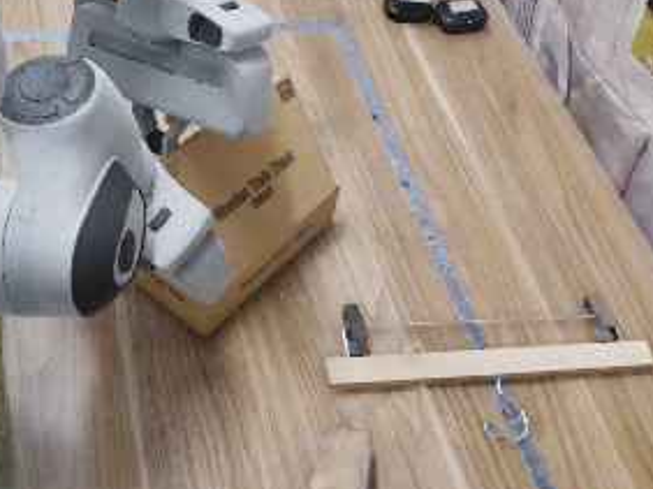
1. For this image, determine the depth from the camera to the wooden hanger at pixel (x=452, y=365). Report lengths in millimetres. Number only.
918
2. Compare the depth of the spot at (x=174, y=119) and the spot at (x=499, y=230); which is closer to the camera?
spot at (x=174, y=119)
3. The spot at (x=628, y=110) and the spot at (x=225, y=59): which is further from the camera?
spot at (x=628, y=110)
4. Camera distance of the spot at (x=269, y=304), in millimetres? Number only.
944
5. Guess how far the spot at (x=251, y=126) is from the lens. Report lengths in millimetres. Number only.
749
